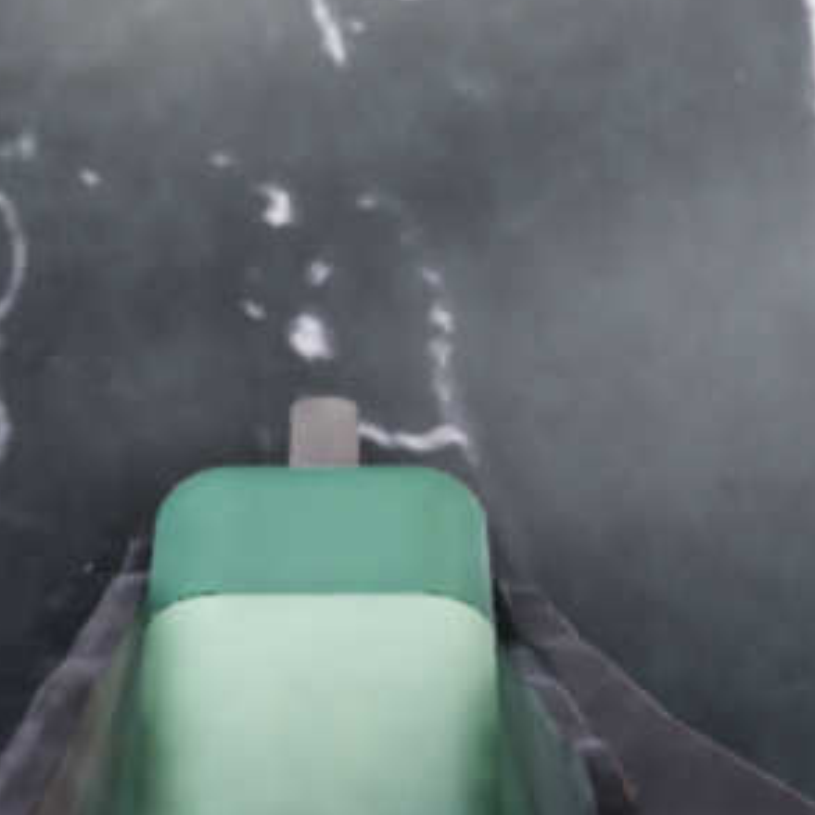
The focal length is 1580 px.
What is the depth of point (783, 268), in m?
0.158
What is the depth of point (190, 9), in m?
0.157
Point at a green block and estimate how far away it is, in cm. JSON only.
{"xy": [376, 780], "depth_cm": 10.9}
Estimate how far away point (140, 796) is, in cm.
11.1
